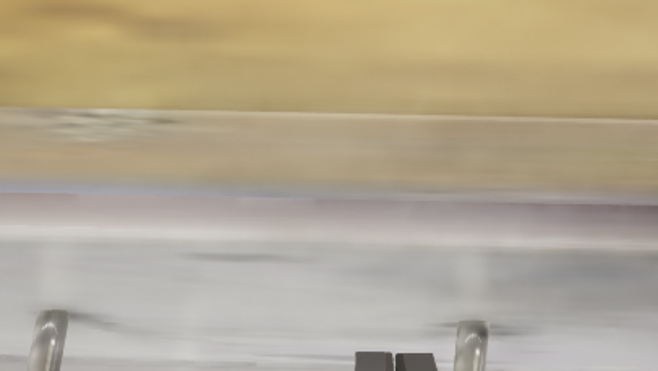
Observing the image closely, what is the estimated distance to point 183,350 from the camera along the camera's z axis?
314mm

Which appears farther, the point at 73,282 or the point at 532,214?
the point at 73,282

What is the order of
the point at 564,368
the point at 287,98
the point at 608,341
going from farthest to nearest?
the point at 564,368 > the point at 608,341 > the point at 287,98

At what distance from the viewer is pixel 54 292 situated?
24.6 cm

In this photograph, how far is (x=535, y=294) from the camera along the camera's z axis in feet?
0.754

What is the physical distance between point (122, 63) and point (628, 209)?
9.6 centimetres

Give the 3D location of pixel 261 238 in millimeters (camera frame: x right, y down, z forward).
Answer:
(-12, 10, 198)

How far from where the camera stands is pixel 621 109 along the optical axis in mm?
148

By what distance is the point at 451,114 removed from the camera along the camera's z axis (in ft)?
0.490

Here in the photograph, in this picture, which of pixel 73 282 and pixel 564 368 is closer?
pixel 73 282

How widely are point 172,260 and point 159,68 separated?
0.069 metres

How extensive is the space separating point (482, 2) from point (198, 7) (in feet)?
0.133

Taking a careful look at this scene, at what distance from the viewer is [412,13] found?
0.505ft

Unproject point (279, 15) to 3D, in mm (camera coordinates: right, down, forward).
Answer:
(-7, -24, 155)

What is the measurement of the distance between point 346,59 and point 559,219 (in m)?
0.063

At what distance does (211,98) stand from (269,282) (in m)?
0.085

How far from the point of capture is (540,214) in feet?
0.642

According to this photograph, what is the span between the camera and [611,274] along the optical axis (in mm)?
211

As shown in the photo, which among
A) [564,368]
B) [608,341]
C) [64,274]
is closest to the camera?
[64,274]

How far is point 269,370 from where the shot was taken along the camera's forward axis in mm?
340

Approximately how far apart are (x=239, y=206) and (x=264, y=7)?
0.175 feet

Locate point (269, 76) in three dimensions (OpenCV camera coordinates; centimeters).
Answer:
(-0.8, -1.5, 15.2)

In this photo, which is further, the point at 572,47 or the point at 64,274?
the point at 64,274
